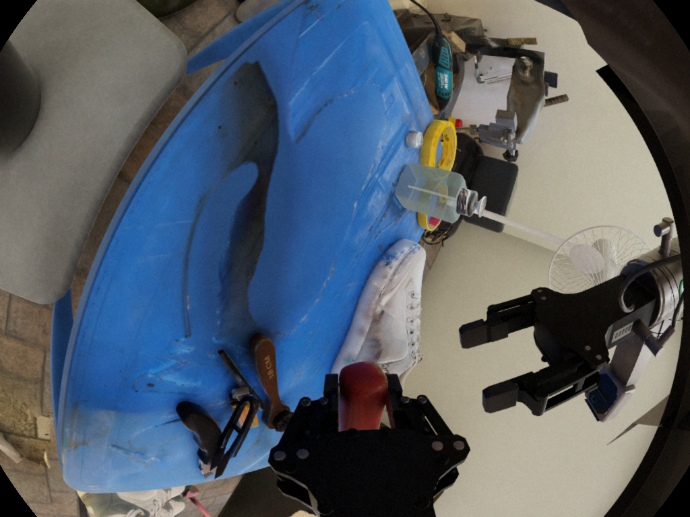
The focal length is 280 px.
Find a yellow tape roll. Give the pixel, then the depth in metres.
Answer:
(449, 143), 0.434 metres

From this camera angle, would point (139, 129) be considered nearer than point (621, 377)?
No

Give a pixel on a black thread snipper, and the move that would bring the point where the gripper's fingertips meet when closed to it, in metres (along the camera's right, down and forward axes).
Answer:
(251, 399), offset (-0.104, 0.059, 0.073)

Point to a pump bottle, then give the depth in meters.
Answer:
[442,197], 0.325 meters

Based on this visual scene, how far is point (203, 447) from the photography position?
0.219 meters

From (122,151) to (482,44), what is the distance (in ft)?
2.808

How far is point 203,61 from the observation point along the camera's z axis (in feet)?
1.349

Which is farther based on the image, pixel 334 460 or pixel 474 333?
pixel 474 333

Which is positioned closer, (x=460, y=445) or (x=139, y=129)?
(x=460, y=445)

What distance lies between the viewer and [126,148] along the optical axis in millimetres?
296

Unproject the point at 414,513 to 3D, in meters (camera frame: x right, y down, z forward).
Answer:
(0.025, 0.093, 0.068)

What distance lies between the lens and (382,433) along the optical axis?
4.34 inches

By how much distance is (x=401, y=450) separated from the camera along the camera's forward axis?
101 millimetres

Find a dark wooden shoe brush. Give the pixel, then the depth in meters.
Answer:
[267, 377], 0.274 meters

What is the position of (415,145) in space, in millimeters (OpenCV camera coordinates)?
(95, -153, 343)

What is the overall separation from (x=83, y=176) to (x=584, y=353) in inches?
21.80

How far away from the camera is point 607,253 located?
0.596 m

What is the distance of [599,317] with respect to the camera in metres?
0.124

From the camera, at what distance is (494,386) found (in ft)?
0.418

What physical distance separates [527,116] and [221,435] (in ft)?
2.298

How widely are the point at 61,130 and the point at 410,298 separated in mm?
563
